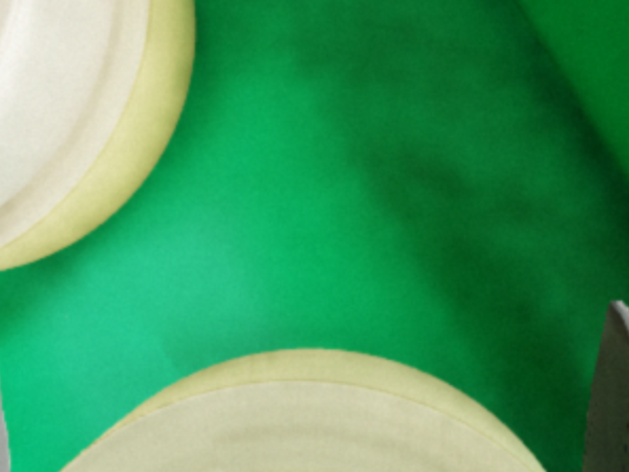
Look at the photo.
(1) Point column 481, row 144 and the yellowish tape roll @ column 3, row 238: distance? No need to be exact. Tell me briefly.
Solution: approx 4 inches
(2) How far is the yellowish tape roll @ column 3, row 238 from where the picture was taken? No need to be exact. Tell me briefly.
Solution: Roughly 8 inches.
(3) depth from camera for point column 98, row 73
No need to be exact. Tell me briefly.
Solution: Close to 8 inches.
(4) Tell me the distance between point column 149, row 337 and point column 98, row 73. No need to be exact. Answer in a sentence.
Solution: That's roughly 3 inches.
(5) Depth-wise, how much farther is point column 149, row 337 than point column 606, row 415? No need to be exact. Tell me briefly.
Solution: About 7 inches.
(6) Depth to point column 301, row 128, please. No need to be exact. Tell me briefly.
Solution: About 10 inches from the camera.
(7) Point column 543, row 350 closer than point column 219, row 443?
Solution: no
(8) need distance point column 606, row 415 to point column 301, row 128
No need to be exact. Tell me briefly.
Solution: Roughly 7 inches.
